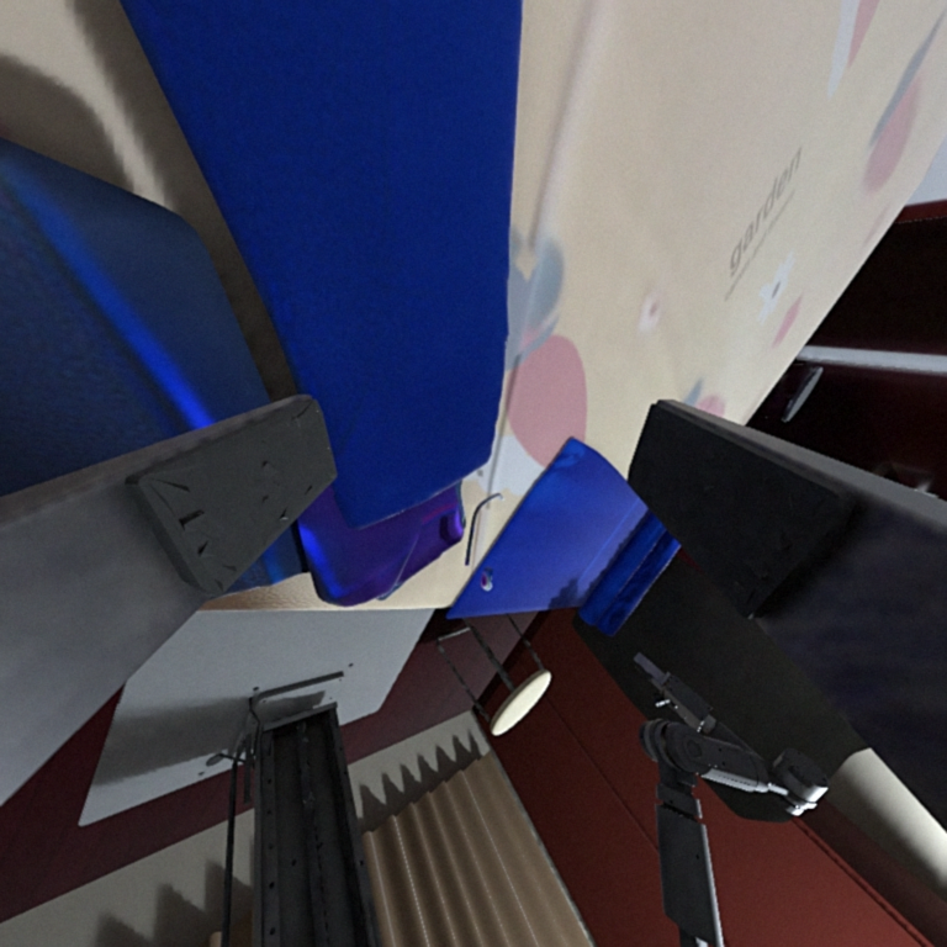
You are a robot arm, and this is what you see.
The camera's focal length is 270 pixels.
Sideways distance, fingertips to the bright blue towel located at (582, 520)?
=> right 17.0 centimetres
Fingertips to the spot at (366, 130): how far?
=> 14.3 centimetres
Which is closer, the spot at (428, 321) or the spot at (677, 111), to the gripper fingertips?
=> the spot at (428, 321)
